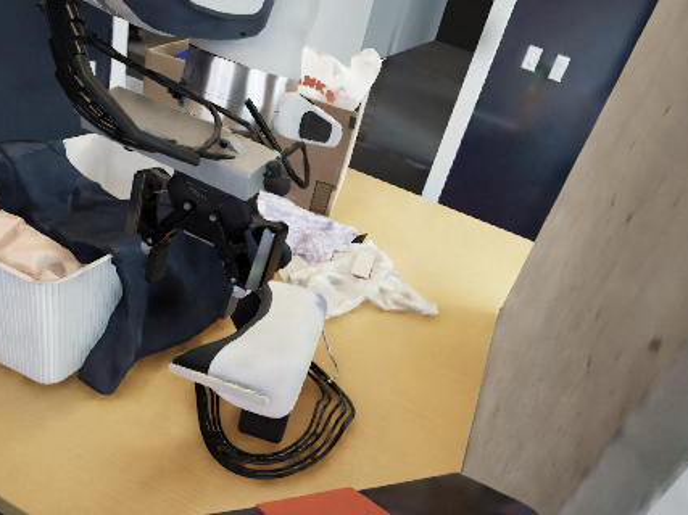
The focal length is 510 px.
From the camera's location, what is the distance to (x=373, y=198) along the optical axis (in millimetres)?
1425

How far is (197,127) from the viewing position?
348 mm

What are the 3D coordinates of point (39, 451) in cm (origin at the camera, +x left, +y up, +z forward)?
(32.2, -20.5, 54.8)

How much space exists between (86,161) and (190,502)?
623 mm

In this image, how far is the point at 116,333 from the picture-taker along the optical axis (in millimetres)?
629

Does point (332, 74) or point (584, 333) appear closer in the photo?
point (584, 333)

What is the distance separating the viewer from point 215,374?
550 mm

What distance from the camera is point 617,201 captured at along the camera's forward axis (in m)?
0.48

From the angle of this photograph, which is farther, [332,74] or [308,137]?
[332,74]

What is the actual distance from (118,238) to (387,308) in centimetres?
49.1

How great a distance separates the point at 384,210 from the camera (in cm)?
137.6

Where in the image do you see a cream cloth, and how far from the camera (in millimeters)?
(340, 277), 961 millimeters

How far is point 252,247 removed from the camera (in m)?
0.82

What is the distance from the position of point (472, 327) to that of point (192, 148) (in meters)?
0.79

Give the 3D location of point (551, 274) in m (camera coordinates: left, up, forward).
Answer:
(-0.264, -0.021, 0.647)

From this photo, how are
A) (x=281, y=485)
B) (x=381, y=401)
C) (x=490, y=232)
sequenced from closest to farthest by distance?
1. (x=281, y=485)
2. (x=381, y=401)
3. (x=490, y=232)

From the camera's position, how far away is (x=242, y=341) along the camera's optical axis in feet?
1.82

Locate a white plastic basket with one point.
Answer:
(55,340)

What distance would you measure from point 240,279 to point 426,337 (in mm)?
536

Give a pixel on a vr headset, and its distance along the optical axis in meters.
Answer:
(258, 350), 0.552 meters
